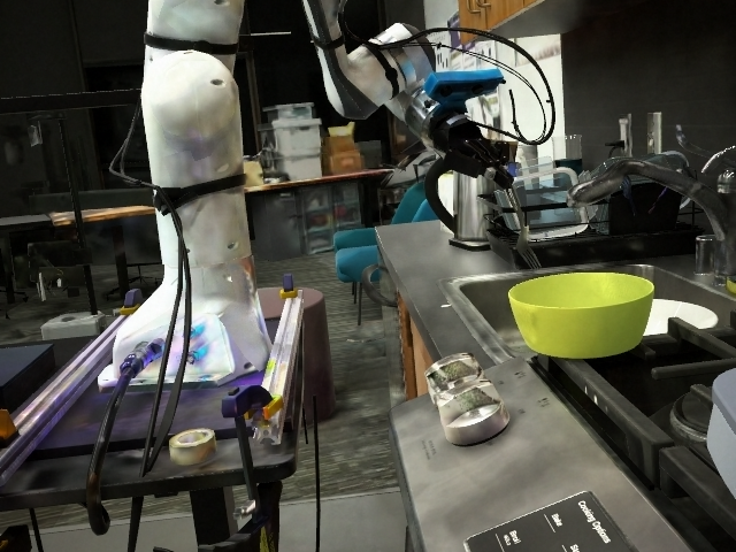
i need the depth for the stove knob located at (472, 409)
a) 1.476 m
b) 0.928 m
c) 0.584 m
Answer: c) 0.584 m
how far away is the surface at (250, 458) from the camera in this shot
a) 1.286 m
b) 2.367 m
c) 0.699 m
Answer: c) 0.699 m
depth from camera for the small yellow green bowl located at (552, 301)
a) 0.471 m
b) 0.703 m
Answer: b) 0.703 m
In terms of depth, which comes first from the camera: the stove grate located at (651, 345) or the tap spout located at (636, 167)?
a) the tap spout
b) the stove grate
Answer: b) the stove grate
